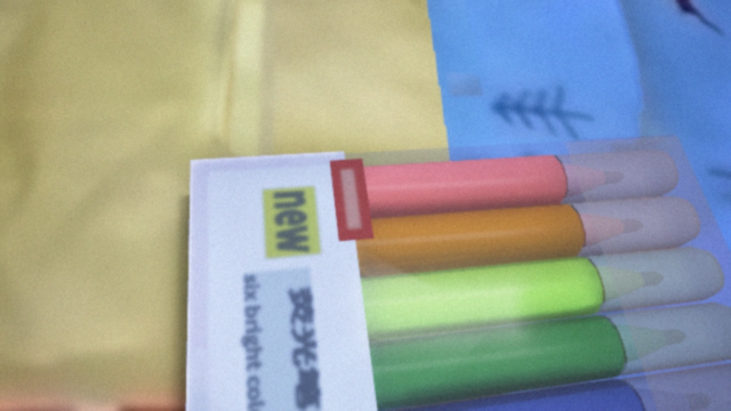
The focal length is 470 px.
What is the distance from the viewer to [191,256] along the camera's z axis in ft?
0.349

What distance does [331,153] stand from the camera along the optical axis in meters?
0.121

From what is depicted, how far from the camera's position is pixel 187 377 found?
0.096 m

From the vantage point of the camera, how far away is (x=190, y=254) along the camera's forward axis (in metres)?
0.106
